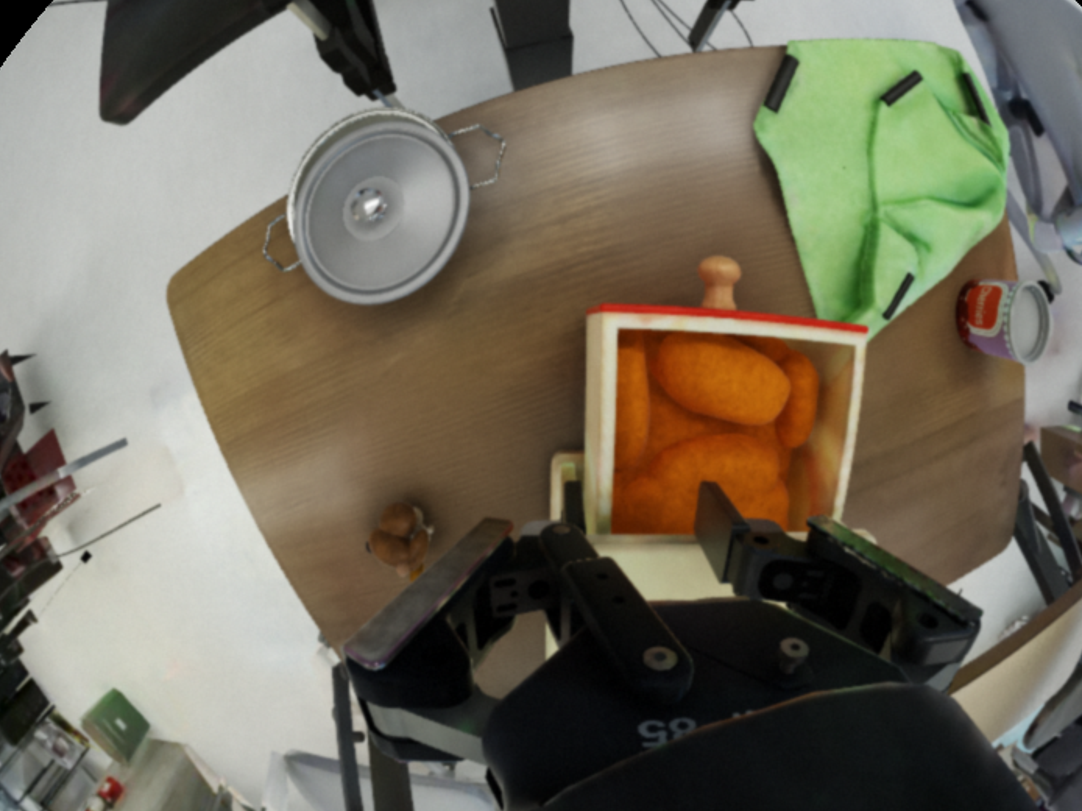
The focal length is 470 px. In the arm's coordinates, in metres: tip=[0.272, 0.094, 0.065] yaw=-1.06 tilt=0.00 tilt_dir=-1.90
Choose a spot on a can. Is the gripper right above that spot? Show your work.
Can: pixel (990, 308)
Going straight down, the gripper lands at: (625, 467)
Gap right in the image ≈ 0.254 m
Gap up in the image ≈ 0.101 m
Image right, in the arm's axes = (cos(yaw), sin(yaw)) = (cos(-1.06), sin(-1.06)) = (0.489, -0.872)
Image up, in the arm's axes = (-sin(yaw), cos(yaw)) = (0.872, 0.489)
Move = gap right × image right + gap up × image up = 0.254 × (0.489, -0.872) + 0.101 × (0.872, 0.489) = (0.212, -0.172) m
New position = tip + move = (0.272, 0.094) + (0.212, -0.172) = (0.484, -0.078) m
Length of the move = √(0.212² + (-0.172)²) = 0.273 m
Lined up (within 0.02 m)? 0.273 ≥ 0.02, so no
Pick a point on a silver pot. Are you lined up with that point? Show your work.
Silver pot: pixel (384, 111)
Going straight down, the gripper lands at: (625, 467)
Gap right in the image ≈ -0.123 m
Gap up in the image ≈ 0.178 m
Image right, in the arm's axes = (cos(yaw), sin(yaw)) = (cos(-1.06), sin(-1.06)) = (0.489, -0.872)
Image up, in the arm's axes = (-sin(yaw), cos(yaw)) = (0.872, 0.489)
Move = gap right × image right + gap up × image up = -0.123 × (0.489, -0.872) + 0.178 × (0.872, 0.489) = (0.095, 0.194) m
New position = tip + move = (0.272, 0.094) + (0.095, 0.194) = (0.367, 0.288) m
Length of the move = √(0.095² + 0.194²) = 0.216 m
Lined up (within 0.02 m)? 0.216 ≥ 0.02, so no
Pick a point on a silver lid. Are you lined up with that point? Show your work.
Silver lid: pixel (387, 187)
Going straight down, the gripper lands at: (625, 467)
Gap right in the image ≈ -0.116 m
Gap up in the image ≈ 0.132 m
Image right, in the arm's axes = (cos(yaw), sin(yaw)) = (cos(-1.06), sin(-1.06)) = (0.489, -0.872)
Image up, in the arm's axes = (-sin(yaw), cos(yaw)) = (0.872, 0.489)
Move = gap right × image right + gap up × image up = -0.116 × (0.489, -0.872) + 0.132 × (0.872, 0.489) = (0.058, 0.166) m
New position = tip + move = (0.272, 0.094) + (0.058, 0.166) = (0.330, 0.260) m
Length of the move = √(0.058² + 0.166²) = 0.176 m
Lined up (within 0.02 m)? 0.176 ≥ 0.02, so no
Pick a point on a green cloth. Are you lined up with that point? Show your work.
Green cloth: pixel (897, 144)
Going straight down, the gripper lands at: (625, 467)
Gap right in the image ≈ 0.183 m
Gap up in the image ≈ 0.199 m
Image right, in the arm's axes = (cos(yaw), sin(yaw)) = (cos(-1.06), sin(-1.06)) = (0.489, -0.872)
Image up, in the arm's axes = (-sin(yaw), cos(yaw)) = (0.872, 0.489)
Move = gap right × image right + gap up × image up = 0.183 × (0.489, -0.872) + 0.199 × (0.872, 0.489) = (0.263, -0.062) m
New position = tip + move = (0.272, 0.094) + (0.263, -0.062) = (0.535, 0.032) m
Length of the move = √(0.263² + (-0.062)²) = 0.270 m
Lined up (within 0.02 m)? 0.270 ≥ 0.02, so no
